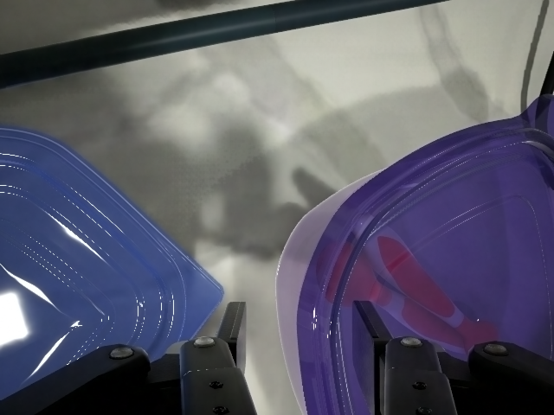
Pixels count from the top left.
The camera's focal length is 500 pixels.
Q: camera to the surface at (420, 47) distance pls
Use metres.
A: It's about 0.255m away.
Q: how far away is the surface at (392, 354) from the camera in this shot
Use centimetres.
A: Maybe 11.3cm.
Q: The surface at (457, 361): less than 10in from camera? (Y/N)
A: Y
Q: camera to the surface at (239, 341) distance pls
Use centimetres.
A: 13.6cm from the camera.
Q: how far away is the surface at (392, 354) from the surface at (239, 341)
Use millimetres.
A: 43mm
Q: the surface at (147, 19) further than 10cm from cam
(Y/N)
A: Y
